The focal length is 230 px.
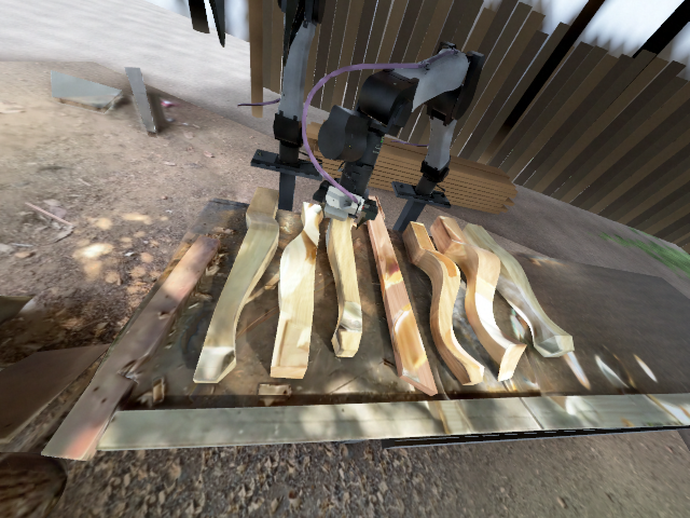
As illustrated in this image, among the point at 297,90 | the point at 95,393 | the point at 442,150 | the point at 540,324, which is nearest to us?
the point at 95,393

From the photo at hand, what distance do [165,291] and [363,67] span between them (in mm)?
474

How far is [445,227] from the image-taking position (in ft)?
2.14

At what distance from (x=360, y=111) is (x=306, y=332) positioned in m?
0.39

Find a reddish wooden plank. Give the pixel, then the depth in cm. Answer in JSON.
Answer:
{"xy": [418, 372], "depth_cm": 37.3}

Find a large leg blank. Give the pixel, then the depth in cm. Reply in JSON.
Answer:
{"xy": [303, 269], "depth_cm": 39.7}

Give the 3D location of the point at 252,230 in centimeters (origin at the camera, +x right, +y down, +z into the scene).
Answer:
(-17.5, -5.4, 42.8)

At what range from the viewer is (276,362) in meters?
0.30

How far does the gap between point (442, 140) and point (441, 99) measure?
12.0 centimetres

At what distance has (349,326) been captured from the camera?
367 mm

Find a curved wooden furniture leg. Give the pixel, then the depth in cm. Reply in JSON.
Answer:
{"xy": [436, 264], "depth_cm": 52.4}

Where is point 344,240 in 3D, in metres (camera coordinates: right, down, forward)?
(-0.001, -0.040, 0.482)

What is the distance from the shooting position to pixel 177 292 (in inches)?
14.30

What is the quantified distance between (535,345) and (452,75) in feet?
1.94

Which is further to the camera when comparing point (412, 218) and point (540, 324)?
point (412, 218)

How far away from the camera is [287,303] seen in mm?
359

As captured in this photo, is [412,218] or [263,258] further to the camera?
[412,218]

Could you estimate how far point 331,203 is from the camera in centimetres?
37.8

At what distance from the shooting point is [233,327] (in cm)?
33.4

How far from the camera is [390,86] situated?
0.35 metres
